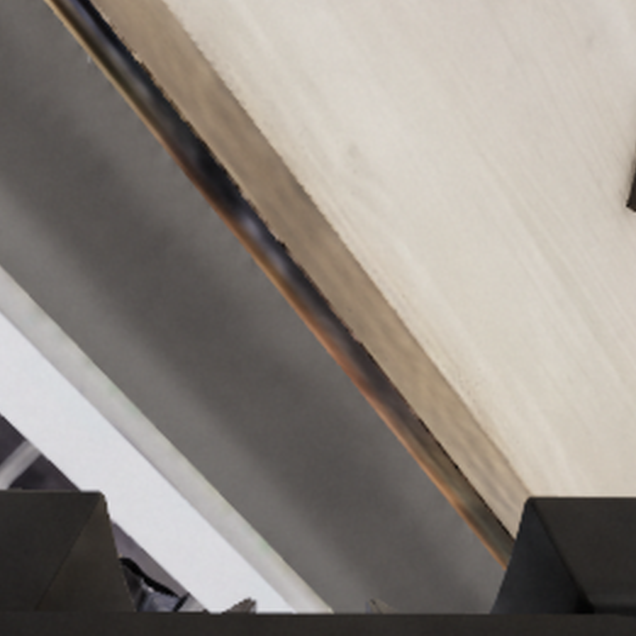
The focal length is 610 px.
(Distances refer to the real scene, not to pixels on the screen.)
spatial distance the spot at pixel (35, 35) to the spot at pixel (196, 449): 21.7 centimetres
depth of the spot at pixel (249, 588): 22.8 centimetres
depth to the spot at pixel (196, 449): 32.5 centimetres
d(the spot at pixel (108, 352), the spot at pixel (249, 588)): 13.0 centimetres
